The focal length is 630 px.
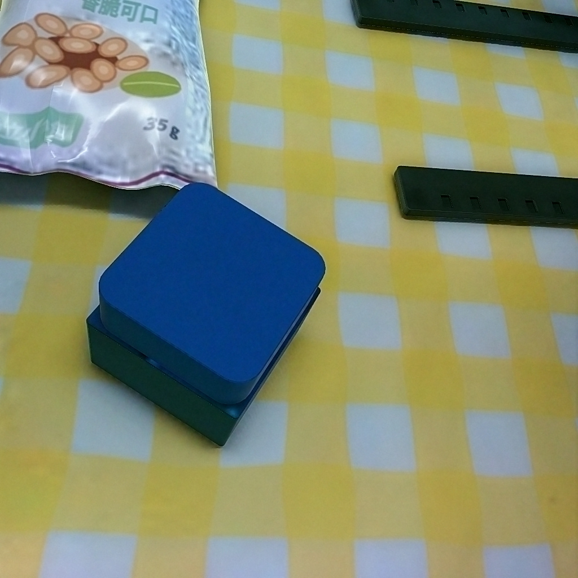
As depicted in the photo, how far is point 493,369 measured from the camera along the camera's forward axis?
0.289m

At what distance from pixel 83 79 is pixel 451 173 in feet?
0.615

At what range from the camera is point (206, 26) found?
35.4 cm

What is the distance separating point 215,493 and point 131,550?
3.5 centimetres

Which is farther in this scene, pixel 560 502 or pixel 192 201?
pixel 560 502

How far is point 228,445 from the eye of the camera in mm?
244

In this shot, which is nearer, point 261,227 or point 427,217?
point 261,227

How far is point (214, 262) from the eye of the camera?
8.32 inches

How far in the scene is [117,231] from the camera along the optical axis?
0.912ft

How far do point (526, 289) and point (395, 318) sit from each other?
0.077m

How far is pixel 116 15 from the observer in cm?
28.4

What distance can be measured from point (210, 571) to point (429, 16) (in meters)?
0.341

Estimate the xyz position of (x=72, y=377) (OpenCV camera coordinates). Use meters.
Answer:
(-0.084, 0.034, 0.243)

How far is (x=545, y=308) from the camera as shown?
313 mm

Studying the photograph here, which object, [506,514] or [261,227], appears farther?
[506,514]

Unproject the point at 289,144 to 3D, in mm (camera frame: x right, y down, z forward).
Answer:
(0, -75, 326)

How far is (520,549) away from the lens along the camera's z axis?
25.1 centimetres
